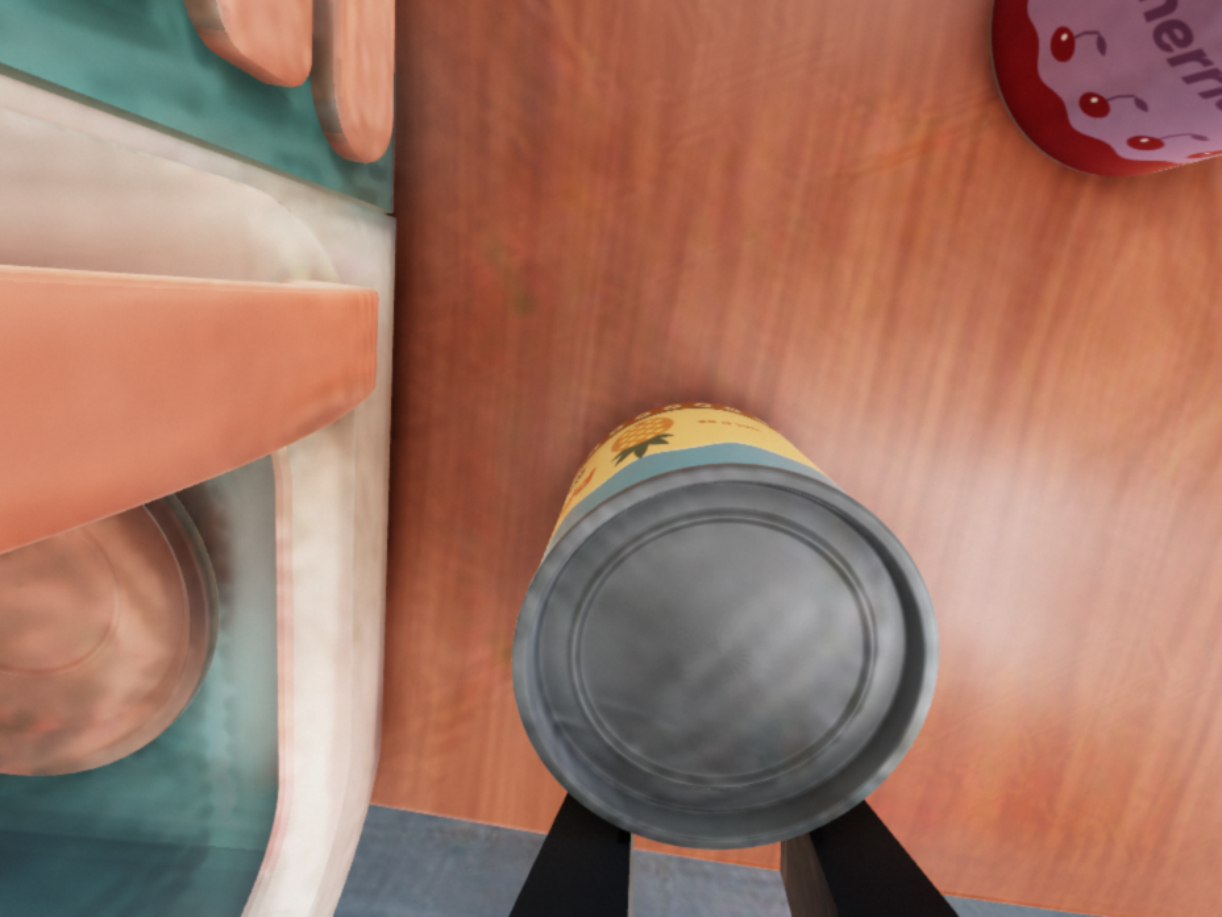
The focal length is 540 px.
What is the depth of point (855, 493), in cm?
13.5
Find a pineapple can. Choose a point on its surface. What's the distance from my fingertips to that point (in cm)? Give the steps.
Where the fingertips would meet: pixel (706, 809), depth ≈ 10.9 cm
Pineapple can: pixel (686, 701), depth ≈ 8.7 cm
Forward = object depth - fingertip depth = 8.7 - 10.9 = -2.2 cm
Right of the fingertips ≈ -0.6 cm
Down from the fingertips ≈ -3.3 cm
Total distance = sqrt(forward^2 + right^2 + down^2) = sqrt((-2.2)^2 + (-0.6)^2 + (-3.3)^2) = 4.0 cm
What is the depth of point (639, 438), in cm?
10.5
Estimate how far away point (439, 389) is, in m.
0.129
